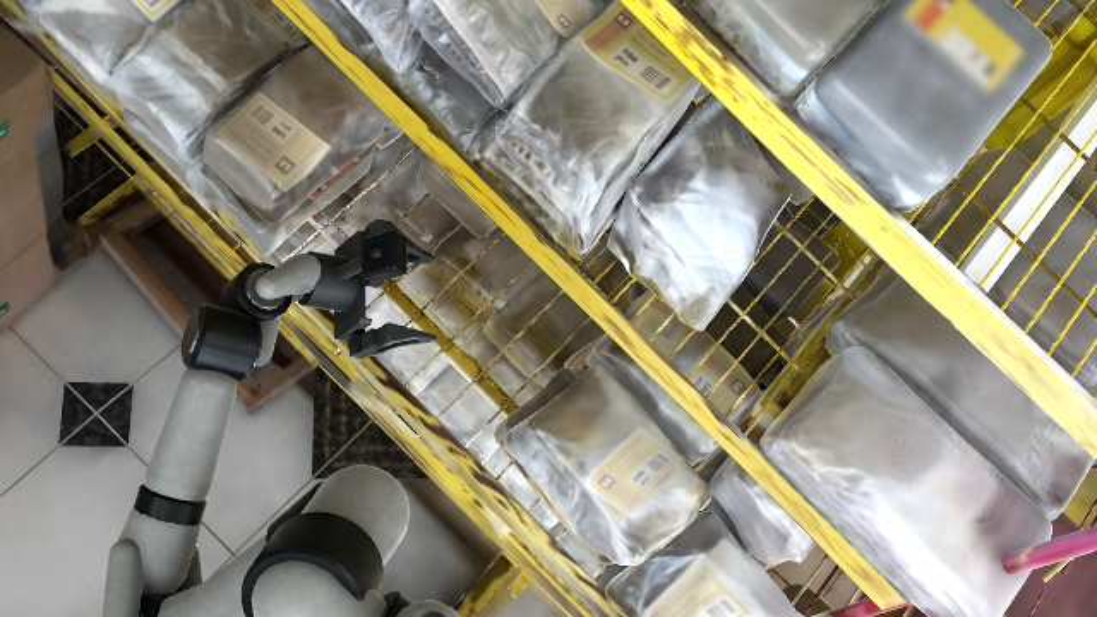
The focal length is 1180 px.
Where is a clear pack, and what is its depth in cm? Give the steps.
Position in the image: (602, 432)
Edges: (551, 401), (668, 541)
Size in the image = √((668 − 551)² + (541 − 401)²) = 182 px
Actual size ≈ 18.8 cm
Distance = focal length × actual size ÷ size in the image = 1180 × 18.8 ÷ 182 = 121.9 cm
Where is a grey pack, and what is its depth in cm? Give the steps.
Position in the image: (912, 122)
Edges: (867, 25), (987, 138)
Size in the image = √((987 − 867)² + (138 − 25)²) = 165 px
Actual size ≈ 12.6 cm
Distance = focal length × actual size ÷ size in the image = 1180 × 12.6 ÷ 165 = 90.1 cm
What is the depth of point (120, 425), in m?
2.09
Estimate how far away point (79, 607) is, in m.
1.98
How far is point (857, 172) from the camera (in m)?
0.93
